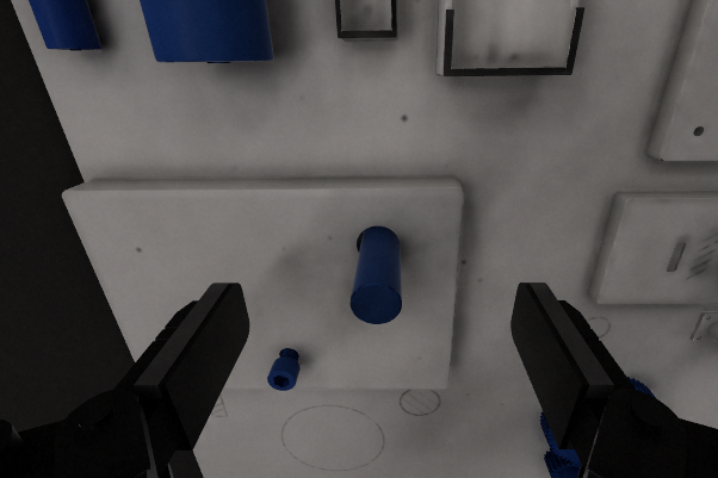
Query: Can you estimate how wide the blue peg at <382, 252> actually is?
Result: Roughly 14 millimeters.
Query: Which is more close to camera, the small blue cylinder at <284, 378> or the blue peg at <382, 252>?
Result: The blue peg.
